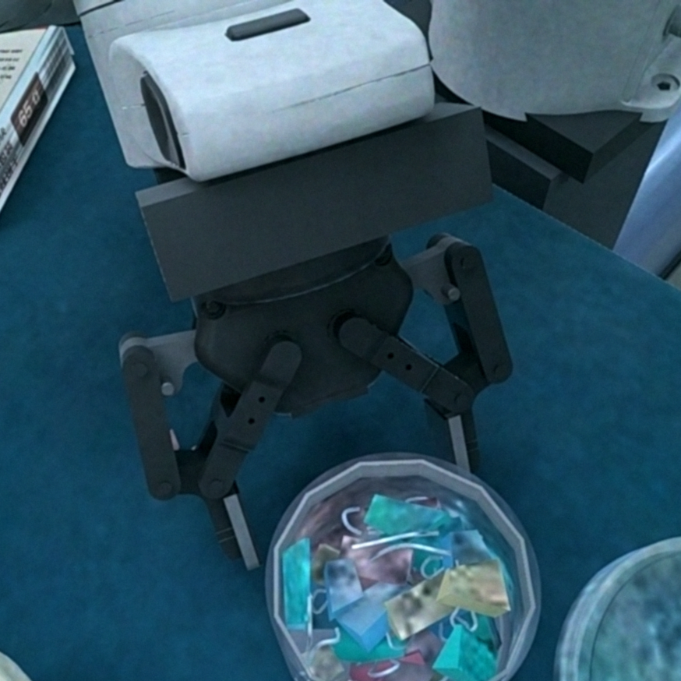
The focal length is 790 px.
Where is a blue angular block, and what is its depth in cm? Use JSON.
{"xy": [344, 594], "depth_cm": 30.0}
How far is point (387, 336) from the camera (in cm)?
28.5
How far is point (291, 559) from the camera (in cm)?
30.0
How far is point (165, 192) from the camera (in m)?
0.200
